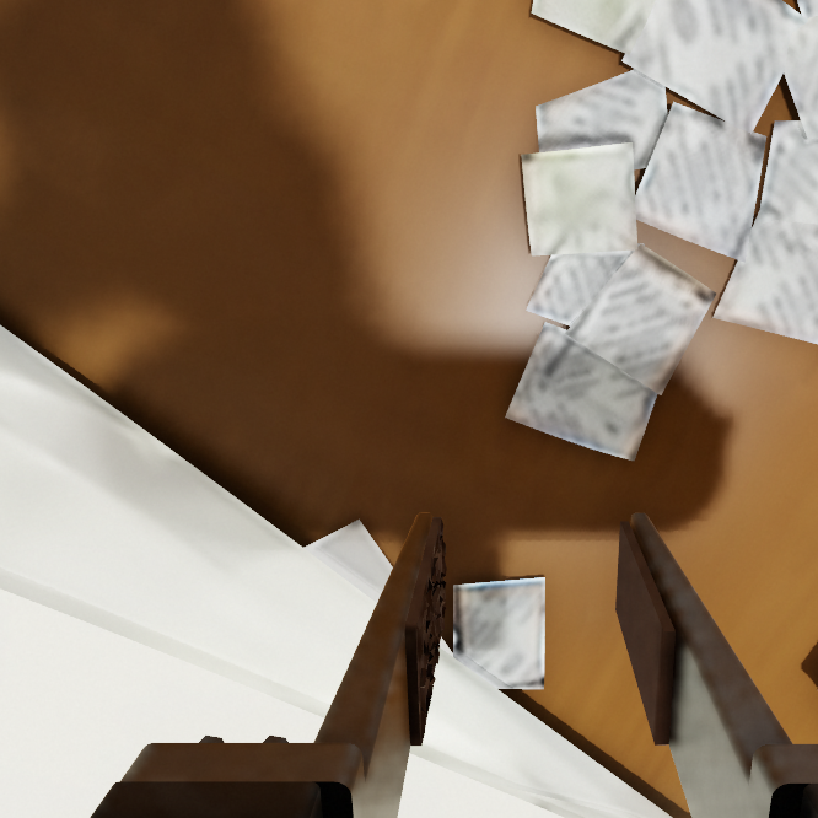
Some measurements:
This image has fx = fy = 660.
Compared with the jaws, is the spot at 694,50 on the left or the right?
right
distance from camera to the spot at 4,531? [centimeters] Just the number.
19.4
3 cm forward along the gripper axis — would that still leave it short of the spot at 46,725? Answer yes or no.
no
The spot at 46,725 left of the gripper? Answer yes or no.
yes
Operator question: is the spot at 4,531 to the gripper's left in this view? Answer yes or no.
yes
how far forward must the claw go to be level with the spot at 694,50
[centimeters] Just the number.
3.6
Find the gripper-frame vertical offset from the pointing axis to the spot at 694,50. [centimeters]
up by 12.0
